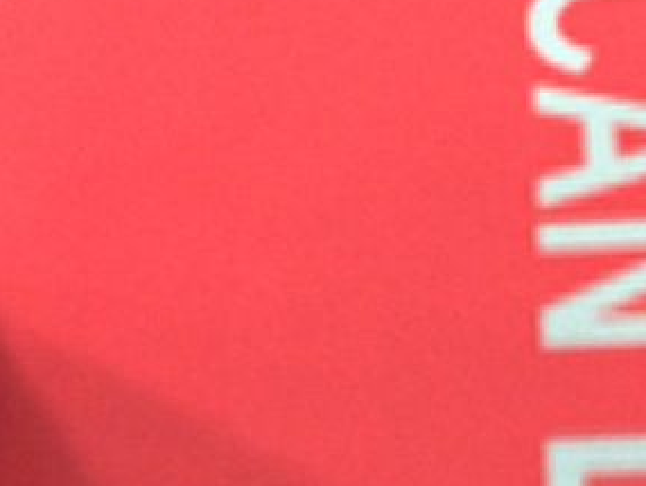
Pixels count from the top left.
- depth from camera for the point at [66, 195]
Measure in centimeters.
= 9.0
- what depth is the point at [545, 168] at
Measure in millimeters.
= 86
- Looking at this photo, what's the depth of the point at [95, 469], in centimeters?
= 7.8
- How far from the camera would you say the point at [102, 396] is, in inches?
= 3.2
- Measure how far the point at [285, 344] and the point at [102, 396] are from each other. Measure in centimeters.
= 1.0
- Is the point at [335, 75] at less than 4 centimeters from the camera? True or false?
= false
